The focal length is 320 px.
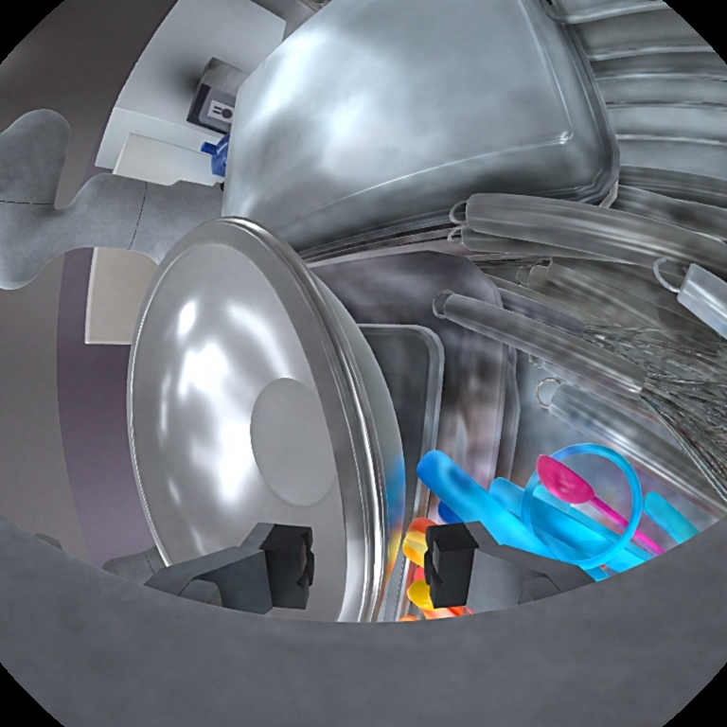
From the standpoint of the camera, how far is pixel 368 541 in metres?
0.079

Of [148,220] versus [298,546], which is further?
[148,220]

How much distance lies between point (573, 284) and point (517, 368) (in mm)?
69

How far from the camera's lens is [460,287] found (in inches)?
6.45

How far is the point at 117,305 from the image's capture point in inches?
51.46

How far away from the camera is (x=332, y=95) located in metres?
0.150

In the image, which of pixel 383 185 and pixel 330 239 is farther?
pixel 330 239

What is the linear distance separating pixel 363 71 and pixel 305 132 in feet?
0.185

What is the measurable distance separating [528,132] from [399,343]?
0.414ft

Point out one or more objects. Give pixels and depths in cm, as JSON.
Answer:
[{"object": "steel bowl", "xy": [331, 310], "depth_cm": 9.2}, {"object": "large whisk", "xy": [486, 215], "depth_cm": 11.0}, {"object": "metal whisk", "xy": [704, 298], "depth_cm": 5.4}]

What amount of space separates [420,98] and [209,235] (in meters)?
0.119

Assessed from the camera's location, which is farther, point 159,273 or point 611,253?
point 159,273

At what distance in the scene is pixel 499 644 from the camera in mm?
24

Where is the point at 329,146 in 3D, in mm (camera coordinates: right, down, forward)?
(-19, -124, 157)

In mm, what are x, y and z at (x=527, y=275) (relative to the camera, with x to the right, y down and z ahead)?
(108, -57, 189)

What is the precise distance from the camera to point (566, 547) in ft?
0.355

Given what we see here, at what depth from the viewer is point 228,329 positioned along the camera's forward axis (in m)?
0.226

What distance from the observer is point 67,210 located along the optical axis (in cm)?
26.6
